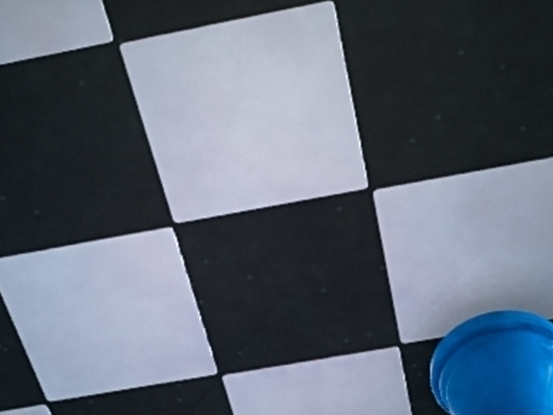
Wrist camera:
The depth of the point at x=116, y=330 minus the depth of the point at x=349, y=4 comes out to 2.1 cm.
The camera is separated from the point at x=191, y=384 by 13.7 cm.
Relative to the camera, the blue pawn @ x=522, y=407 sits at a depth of 11.1 cm.
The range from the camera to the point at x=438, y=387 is 12.0 cm.
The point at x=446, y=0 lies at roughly 11.2 cm from the camera.
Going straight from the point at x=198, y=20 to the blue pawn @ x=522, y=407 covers 4.9 cm.
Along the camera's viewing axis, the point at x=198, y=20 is 11.3 cm out.
